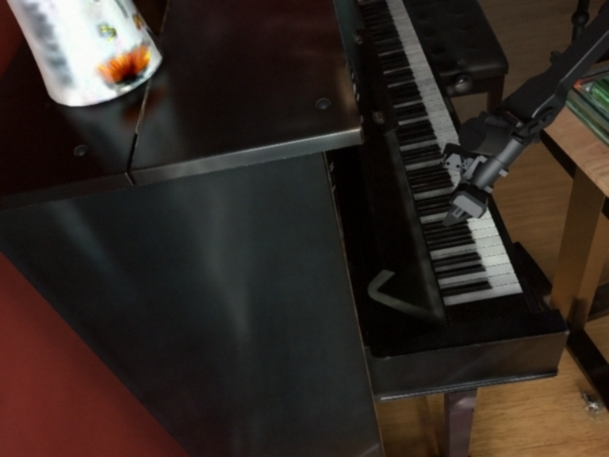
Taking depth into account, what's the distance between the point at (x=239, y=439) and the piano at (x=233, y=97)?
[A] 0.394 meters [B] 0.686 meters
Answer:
[B] 0.686 meters
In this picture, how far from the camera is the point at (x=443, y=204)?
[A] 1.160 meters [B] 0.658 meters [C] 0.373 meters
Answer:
[A] 1.160 meters
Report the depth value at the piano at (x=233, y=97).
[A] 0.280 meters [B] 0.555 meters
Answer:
[B] 0.555 meters
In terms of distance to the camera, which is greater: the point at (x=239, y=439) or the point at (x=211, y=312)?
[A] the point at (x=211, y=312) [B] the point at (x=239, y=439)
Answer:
[B] the point at (x=239, y=439)
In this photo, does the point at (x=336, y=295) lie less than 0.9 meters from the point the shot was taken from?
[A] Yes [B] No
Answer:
[A] Yes
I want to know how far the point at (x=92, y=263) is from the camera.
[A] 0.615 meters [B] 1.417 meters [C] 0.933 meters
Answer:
[A] 0.615 meters
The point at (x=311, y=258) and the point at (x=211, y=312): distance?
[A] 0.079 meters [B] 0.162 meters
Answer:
[B] 0.162 meters
